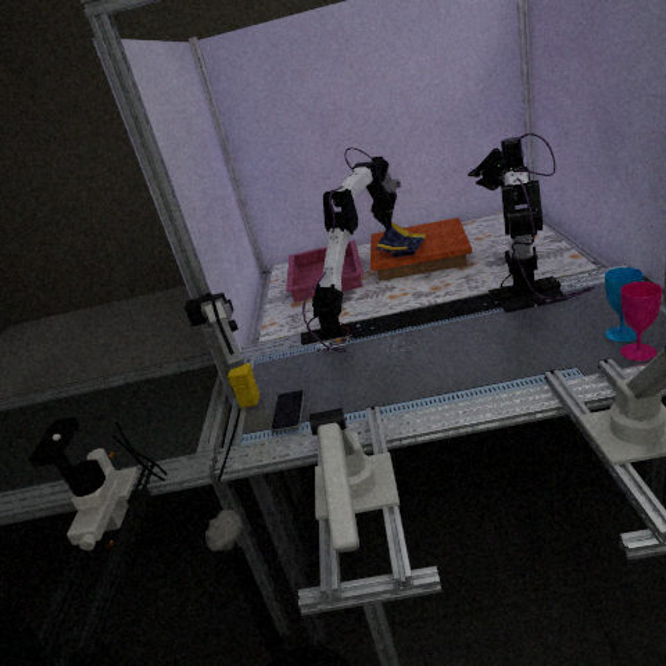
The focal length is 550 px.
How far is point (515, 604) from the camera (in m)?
1.623
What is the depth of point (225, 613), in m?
1.821
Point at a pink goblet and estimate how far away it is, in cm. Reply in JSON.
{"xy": [648, 293], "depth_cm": 125.6}
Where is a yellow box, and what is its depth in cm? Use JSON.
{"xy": [239, 379], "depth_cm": 143.4}
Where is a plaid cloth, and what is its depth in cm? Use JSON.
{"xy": [397, 236], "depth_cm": 206.1}
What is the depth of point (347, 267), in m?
2.204
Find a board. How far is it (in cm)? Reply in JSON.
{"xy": [433, 250], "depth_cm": 196.6}
